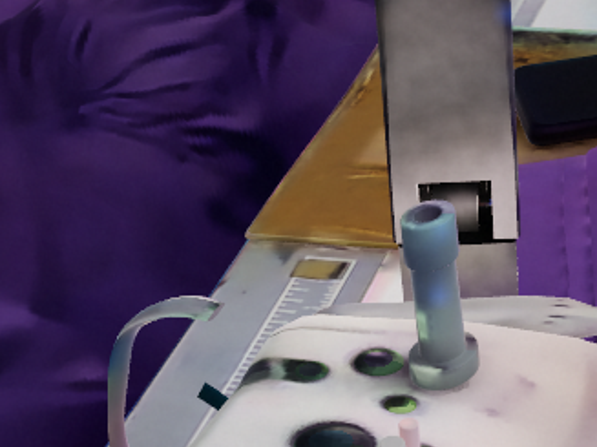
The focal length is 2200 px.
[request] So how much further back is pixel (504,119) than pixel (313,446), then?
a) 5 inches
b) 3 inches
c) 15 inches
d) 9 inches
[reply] a
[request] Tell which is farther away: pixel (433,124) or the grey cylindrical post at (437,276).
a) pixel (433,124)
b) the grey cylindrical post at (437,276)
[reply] a
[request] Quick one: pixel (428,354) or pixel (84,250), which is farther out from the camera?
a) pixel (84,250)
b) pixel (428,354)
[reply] a
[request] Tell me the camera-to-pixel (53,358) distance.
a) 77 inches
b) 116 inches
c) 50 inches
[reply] c
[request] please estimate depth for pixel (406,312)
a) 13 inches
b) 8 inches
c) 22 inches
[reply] c
